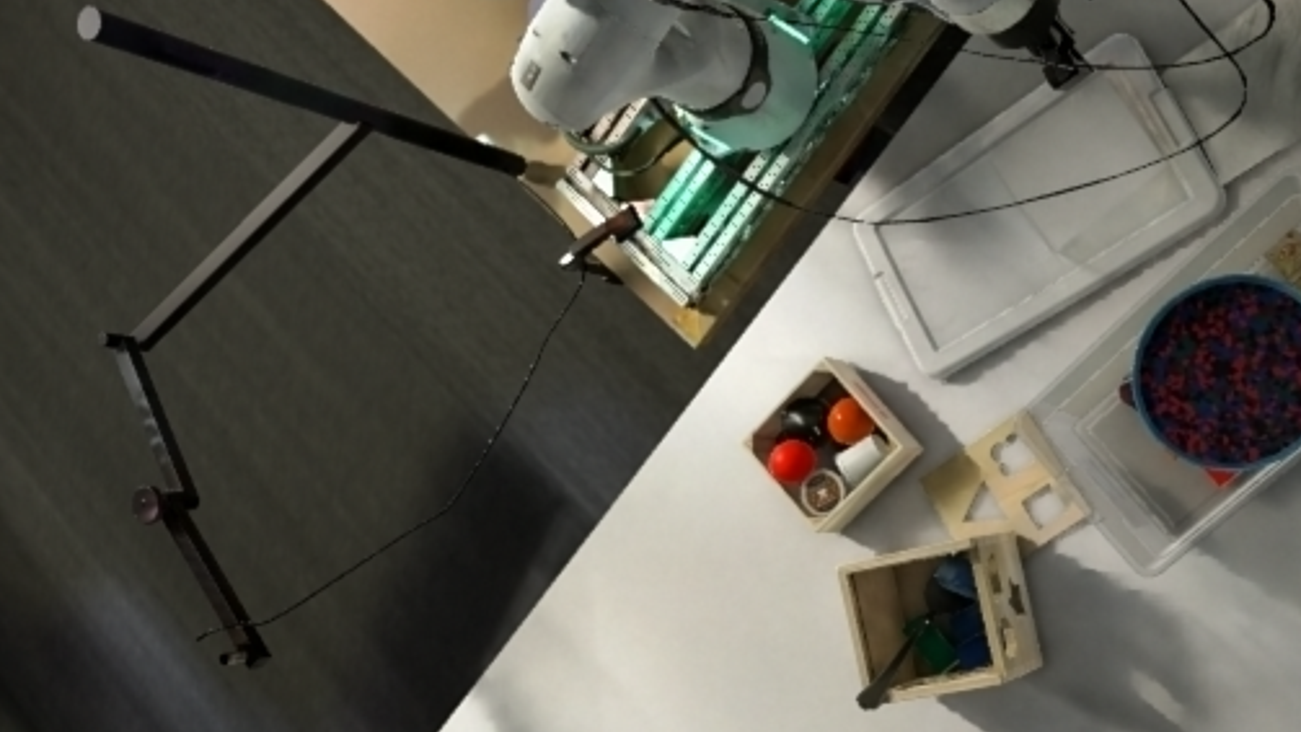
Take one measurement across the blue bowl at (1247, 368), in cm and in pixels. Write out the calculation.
True span: about 17.5 cm
Opposite edges: (1237, 274), (1237, 470)
Span in the image = 470 - 274 = 196 px
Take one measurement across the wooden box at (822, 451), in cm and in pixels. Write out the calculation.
True span: about 14.1 cm
Opposite edges: (781, 493), (876, 398)
Span in the image = sqrt((876 - 781)^2 + (493 - 398)^2) = 134 px
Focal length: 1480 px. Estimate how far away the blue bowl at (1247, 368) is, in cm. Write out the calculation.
Depth = focal length * true span / span in the image = 1480 * 17.5 / 196 = 132.1 cm
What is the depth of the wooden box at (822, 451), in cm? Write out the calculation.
Depth = focal length * true span / span in the image = 1480 * 14.1 / 134 = 155.7 cm
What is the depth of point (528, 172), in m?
1.916
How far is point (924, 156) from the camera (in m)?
1.536
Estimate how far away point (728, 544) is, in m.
1.663
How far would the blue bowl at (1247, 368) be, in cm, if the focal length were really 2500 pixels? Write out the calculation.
Depth = focal length * true span / span in the image = 2500 * 17.5 / 196 = 223.2 cm
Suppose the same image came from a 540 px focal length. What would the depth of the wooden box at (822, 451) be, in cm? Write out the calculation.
Depth = focal length * true span / span in the image = 540 * 14.1 / 134 = 56.8 cm
